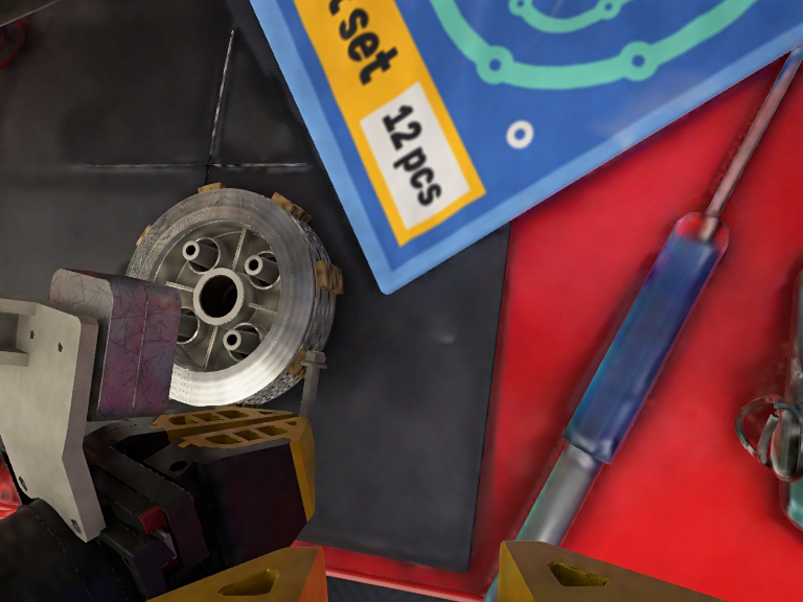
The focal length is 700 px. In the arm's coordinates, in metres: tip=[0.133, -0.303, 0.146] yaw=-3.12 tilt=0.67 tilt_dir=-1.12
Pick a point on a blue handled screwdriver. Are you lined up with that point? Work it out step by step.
Blue handled screwdriver: at (592, 430)
Spot straight below the gripper: (562, 472)
Error right in the image ~ 0.013 m
Error up in the image ~ 0.018 m
Image right, in the arm's axes = (cos(yaw), sin(yaw)) = (cos(-3.12), sin(-3.12)) = (-1.000, -0.022)
Image up, in the arm's axes = (-sin(yaw), cos(yaw)) = (0.022, -1.000)
Move = error right * image right + error up * image up = 0.013 * (-1.000, -0.022) + 0.018 * (0.022, -1.000) = (-0.013, -0.018) m
New position = tip + move = (0.133, -0.303) + (-0.013, -0.018) = (0.120, -0.321) m
Distance to move = sqrt((-0.013)**2 + (-0.018)**2) = 0.022 m
Lined up (within 0.02 m)? 0.022 >= 0.02, so no
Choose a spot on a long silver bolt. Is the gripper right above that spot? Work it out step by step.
Long silver bolt: at (312, 380)
Spot straight below the gripper: (562, 472)
Error right in the image ~ -0.100 m
Error up in the image ~ 0.040 m
Image right, in the arm's axes = (cos(yaw), sin(yaw)) = (cos(-3.12), sin(-3.12)) = (-1.000, -0.022)
Image up, in the arm's axes = (-sin(yaw), cos(yaw)) = (0.022, -1.000)
Move = error right * image right + error up * image up = -0.100 * (-1.000, -0.022) + 0.040 * (0.022, -1.000) = (0.101, -0.038) m
New position = tip + move = (0.133, -0.303) + (0.101, -0.038) = (0.234, -0.341) m
Distance to move = sqrt(0.101**2 + (-0.038)**2) = 0.108 m
Lined up (within 0.02 m)? 0.108 >= 0.02, so no
